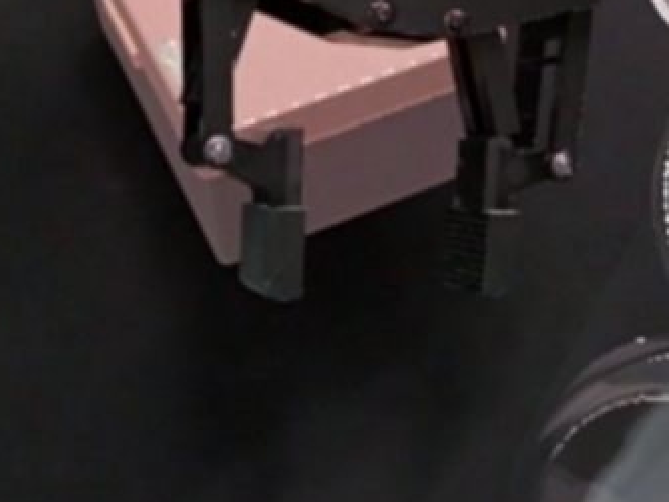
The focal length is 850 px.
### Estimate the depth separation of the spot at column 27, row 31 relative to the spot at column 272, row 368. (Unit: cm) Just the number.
7.1

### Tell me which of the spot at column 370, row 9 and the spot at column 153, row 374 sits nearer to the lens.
spot at column 370, row 9

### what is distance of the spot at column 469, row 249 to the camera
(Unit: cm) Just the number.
18.8

